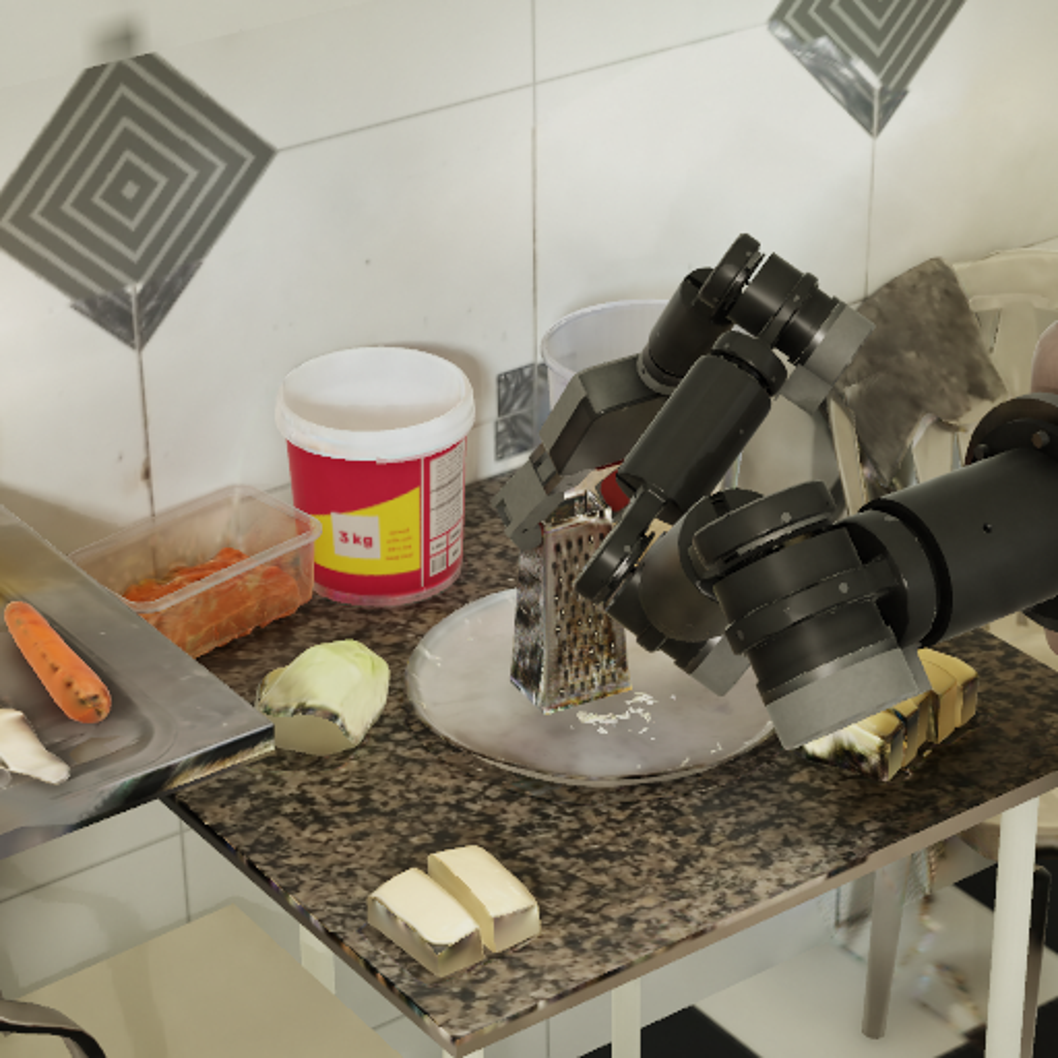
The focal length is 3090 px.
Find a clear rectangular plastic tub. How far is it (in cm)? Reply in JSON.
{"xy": [178, 530], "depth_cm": 286.3}
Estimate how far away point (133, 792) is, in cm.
229.1
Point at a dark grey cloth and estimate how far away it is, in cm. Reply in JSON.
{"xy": [908, 368], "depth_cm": 333.7}
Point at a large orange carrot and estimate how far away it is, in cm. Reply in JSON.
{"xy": [69, 695], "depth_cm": 233.9}
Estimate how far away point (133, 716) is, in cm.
236.7
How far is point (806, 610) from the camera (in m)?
1.920
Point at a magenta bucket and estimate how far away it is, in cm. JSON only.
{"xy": [393, 530], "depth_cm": 282.3}
